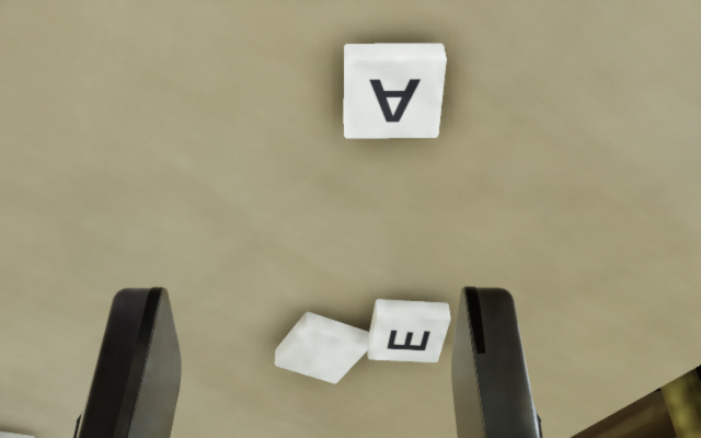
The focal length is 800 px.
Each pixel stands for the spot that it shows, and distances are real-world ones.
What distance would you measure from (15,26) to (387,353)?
11.7 cm

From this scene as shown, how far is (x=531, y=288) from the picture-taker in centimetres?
20.1

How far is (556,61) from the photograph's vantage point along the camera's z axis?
15.4cm

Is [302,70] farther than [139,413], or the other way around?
[302,70]

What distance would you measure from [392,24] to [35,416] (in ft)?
0.54

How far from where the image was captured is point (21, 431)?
243 millimetres

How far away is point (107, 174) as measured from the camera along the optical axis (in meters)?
0.17

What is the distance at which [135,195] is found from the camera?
177 millimetres

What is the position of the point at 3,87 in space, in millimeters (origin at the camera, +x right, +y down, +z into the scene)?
(-68, -26, 156)

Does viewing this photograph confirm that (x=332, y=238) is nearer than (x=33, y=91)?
No

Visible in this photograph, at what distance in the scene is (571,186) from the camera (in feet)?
0.58

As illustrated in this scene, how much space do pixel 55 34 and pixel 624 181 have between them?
0.12m

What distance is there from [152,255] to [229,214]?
0.078 ft

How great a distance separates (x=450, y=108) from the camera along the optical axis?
6.37 inches

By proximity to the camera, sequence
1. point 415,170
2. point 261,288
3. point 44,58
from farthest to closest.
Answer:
point 261,288, point 415,170, point 44,58

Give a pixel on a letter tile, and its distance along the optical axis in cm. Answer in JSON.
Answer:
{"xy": [405, 100], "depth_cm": 15.2}

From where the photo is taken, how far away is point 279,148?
0.17 m

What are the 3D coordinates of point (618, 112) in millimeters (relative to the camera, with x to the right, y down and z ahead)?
(55, -22, 163)
